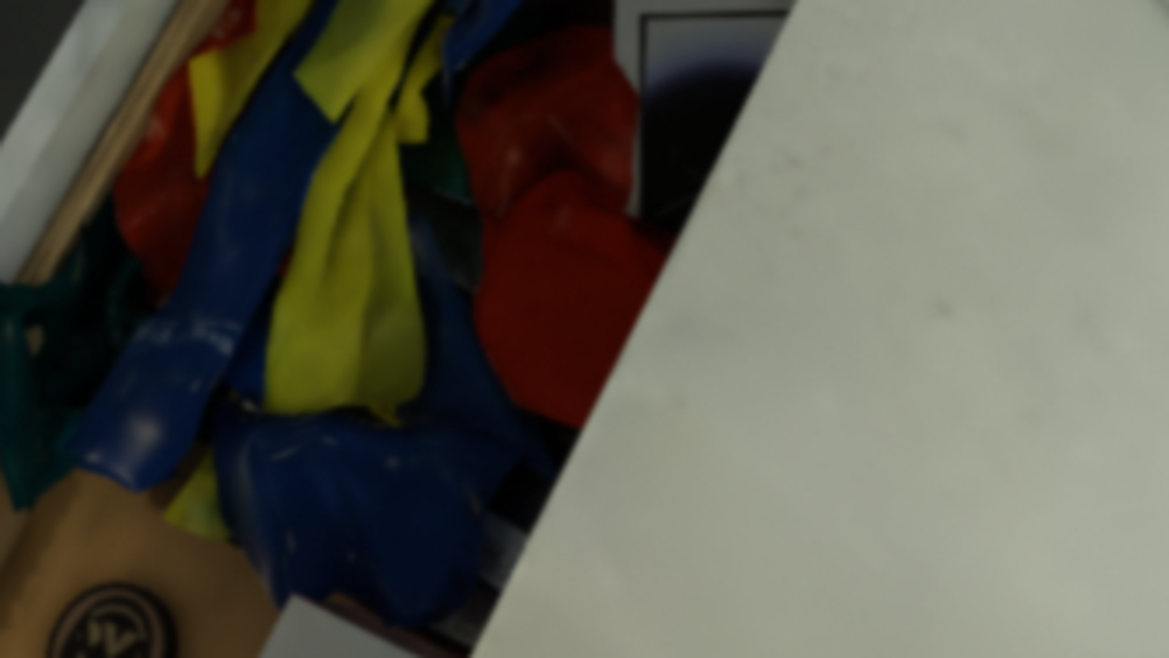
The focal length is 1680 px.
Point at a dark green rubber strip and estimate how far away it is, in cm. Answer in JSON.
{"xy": [99, 306], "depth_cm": 77.3}
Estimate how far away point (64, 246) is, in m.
0.746
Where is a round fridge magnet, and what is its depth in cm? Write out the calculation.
Pixel: (99, 656)
Edges: (45, 651), (177, 651)
Size in pixels = 177 - 45 = 132 px
Real size ≈ 6.3 cm
Distance from the camera = focal length · real size / size in pixels = 1680 · 6.3 / 132 = 80.2 cm
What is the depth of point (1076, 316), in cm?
57.3
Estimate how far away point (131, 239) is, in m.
0.753
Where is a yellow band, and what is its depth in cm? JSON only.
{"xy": [330, 288], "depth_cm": 73.0}
